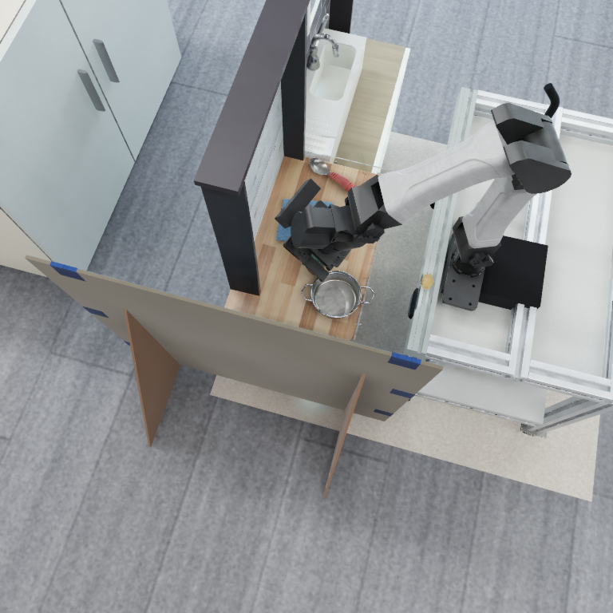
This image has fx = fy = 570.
[request] Is it point (251,409) or the silver metal pot @ (342,303) that's closer to the camera?
[reply] the silver metal pot @ (342,303)
[request] Which is farther from the spot the photo was taken from, the spoon @ (320,170) or point (527,125)?
[reply] the spoon @ (320,170)
[request] What is the distance between the silver metal pot @ (342,303) and point (251,409), measured point to point? Measure in m.
[reply] 0.57 meters
[request] Estimate depth: point (246,504). Measure in m.
[reply] 1.48 meters
[request] Point (528,360) is it farther from camera than point (102,114)?
[reply] no
[request] What's the range from the camera to point (237,536)? Measure in m.
[reply] 1.45 meters
[request] I want to know how far point (144,577) is from the camera. Measure in m.
[reply] 1.42 meters
